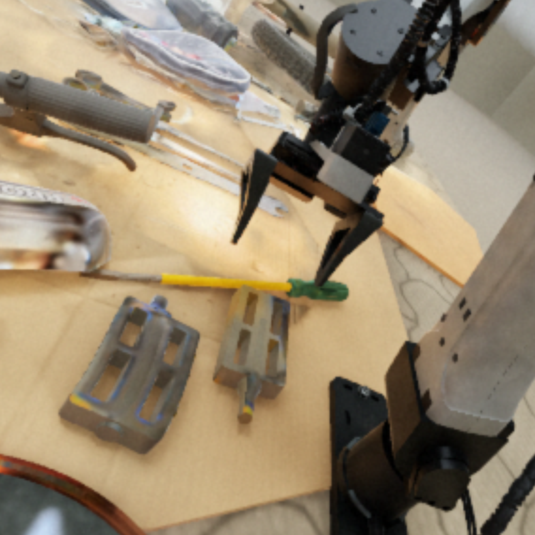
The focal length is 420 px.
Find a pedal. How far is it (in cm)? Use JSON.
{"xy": [257, 381], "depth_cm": 35.1}
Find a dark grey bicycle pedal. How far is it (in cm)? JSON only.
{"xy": [147, 349], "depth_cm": 31.7}
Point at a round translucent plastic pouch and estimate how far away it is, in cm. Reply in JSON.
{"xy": [183, 63], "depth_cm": 74.7}
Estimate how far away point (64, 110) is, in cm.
38.8
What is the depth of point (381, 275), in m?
0.68
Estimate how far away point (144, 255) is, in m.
0.42
